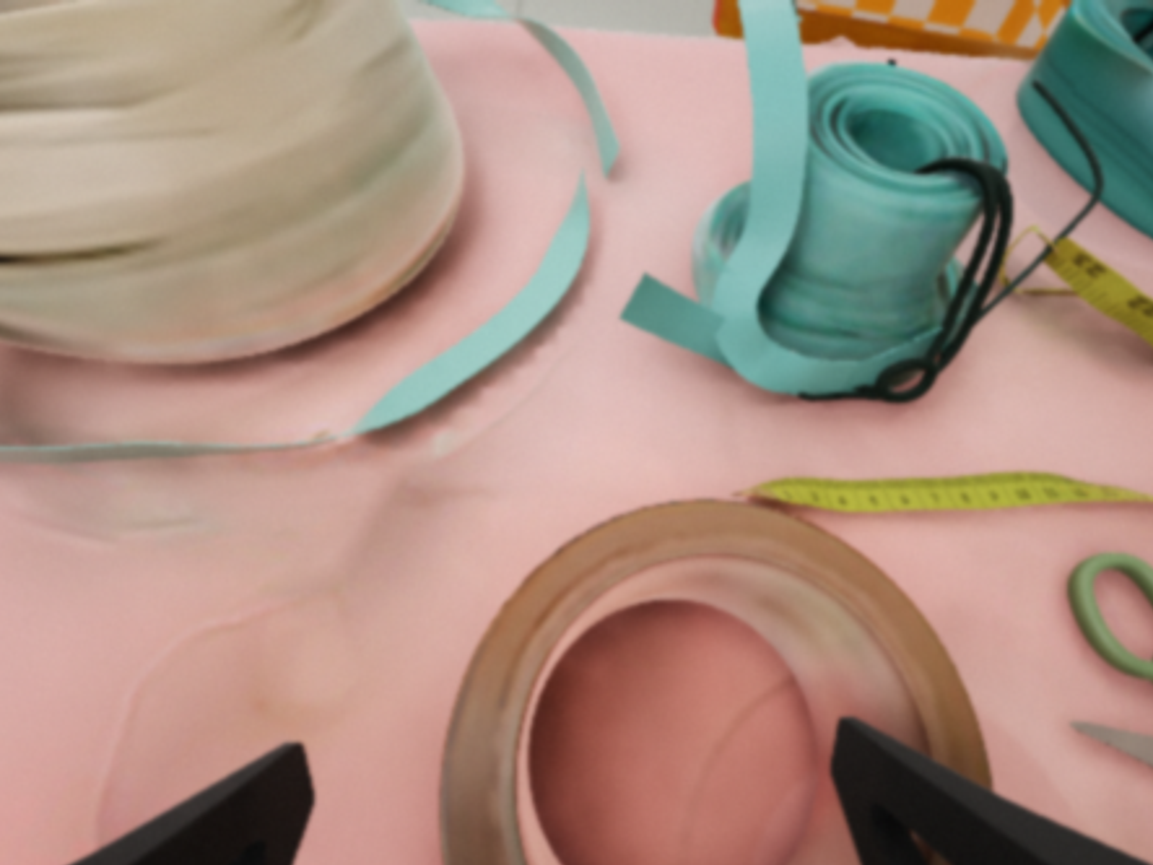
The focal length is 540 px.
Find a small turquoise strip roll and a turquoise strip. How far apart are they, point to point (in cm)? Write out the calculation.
Small turquoise strip roll: at (889, 258), depth ≈ 17.0 cm
Turquoise strip: at (769, 146), depth ≈ 15.8 cm
Gap across the image ≈ 4.9 cm
Depth gap = 17.0 - 15.8 = 1.2 cm
Distance = √(gap across the image² + depth gap²) = √(4.9² + 1.2²) = 5.0 cm
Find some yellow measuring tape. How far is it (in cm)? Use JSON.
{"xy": [1006, 489], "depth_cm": 18.3}
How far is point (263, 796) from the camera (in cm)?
8.4
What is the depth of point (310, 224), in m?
0.148
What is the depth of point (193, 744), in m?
0.135
